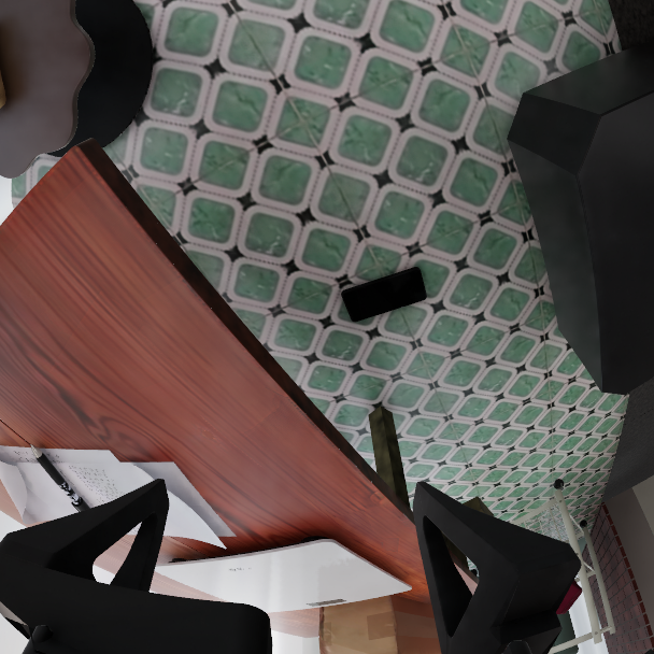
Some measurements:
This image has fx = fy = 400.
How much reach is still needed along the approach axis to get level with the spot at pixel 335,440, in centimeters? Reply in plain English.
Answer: The approach depth from the fingertips to the spot at pixel 335,440 is about 12.3 cm.
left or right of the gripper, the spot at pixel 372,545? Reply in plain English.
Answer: With the gripper as reference, the spot at pixel 372,545 sits to the right.
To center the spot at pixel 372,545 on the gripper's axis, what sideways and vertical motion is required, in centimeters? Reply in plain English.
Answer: To center the spot at pixel 372,545 on the tool axis, the gripper moves 8.2 cm right and 24.4 cm down.
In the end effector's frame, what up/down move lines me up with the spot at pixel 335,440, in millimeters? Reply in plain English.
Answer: The gripper's vertical error to the spot at pixel 335,440, expressed in its own frame, is 51 mm down.
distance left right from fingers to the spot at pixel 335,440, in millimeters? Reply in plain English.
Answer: Relative to the jaws, the side-to-side position of the spot at pixel 335,440 is 28 mm right.
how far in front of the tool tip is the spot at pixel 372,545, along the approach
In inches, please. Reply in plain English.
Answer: The forward distance from the fingertips along the approach axis to the spot at pixel 372,545 is 7.6 in.
